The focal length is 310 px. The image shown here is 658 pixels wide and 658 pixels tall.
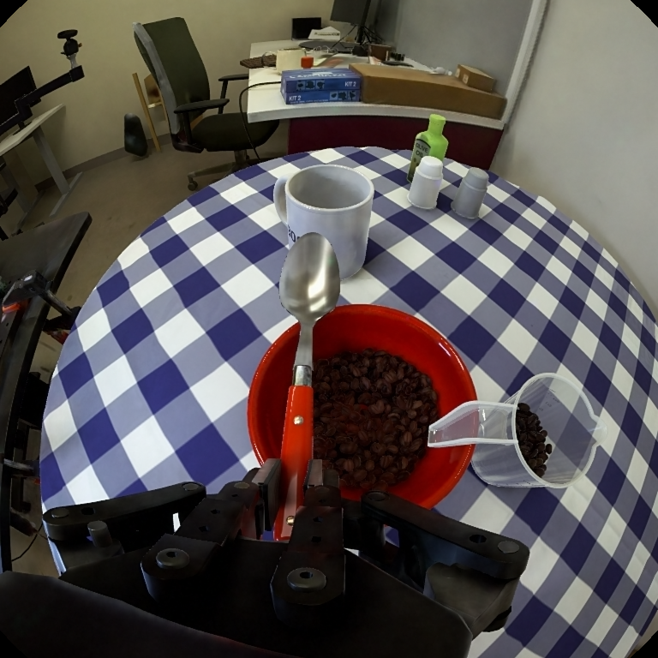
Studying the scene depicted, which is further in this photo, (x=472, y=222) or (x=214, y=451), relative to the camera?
(x=472, y=222)

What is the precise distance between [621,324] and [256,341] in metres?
0.507

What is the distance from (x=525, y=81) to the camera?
0.562 metres

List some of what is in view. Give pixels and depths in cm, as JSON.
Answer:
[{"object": "clear container", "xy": [496, 465], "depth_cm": 18.5}, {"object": "desk chair", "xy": [180, 92], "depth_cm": 105.3}, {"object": "spoon", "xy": [305, 296], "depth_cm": 20.6}, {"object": "flat carton", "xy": [416, 86], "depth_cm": 61.9}, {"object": "dark beans", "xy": [368, 400], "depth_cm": 24.5}]

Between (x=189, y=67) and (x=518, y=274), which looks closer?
(x=518, y=274)

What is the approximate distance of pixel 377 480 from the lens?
20.8 centimetres

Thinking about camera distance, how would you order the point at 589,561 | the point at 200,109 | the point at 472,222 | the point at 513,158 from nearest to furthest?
the point at 589,561, the point at 472,222, the point at 513,158, the point at 200,109

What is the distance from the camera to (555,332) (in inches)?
11.82

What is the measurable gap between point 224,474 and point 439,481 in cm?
16.6

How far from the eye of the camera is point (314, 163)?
17.93 inches

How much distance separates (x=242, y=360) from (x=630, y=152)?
85.0 cm

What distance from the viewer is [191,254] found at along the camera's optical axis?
0.343 metres

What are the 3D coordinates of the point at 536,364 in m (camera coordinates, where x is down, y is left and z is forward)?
(0.038, -0.224, 0.279)

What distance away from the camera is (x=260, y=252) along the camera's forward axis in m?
0.345

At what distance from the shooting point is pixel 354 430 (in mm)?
237

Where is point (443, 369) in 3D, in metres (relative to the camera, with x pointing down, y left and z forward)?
(0.032, -0.090, 0.229)

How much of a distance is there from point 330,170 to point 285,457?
27.0 cm

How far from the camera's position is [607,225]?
0.490 m
